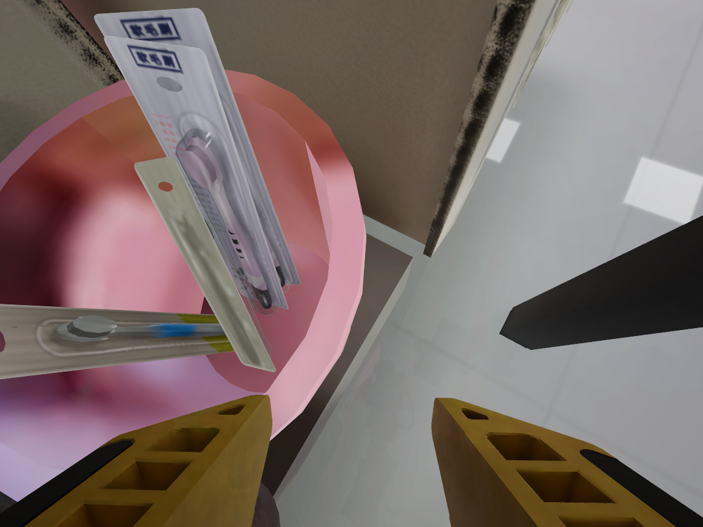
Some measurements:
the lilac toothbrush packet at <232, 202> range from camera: 198 mm
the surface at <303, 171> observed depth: 194 mm
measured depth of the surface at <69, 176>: 192 mm
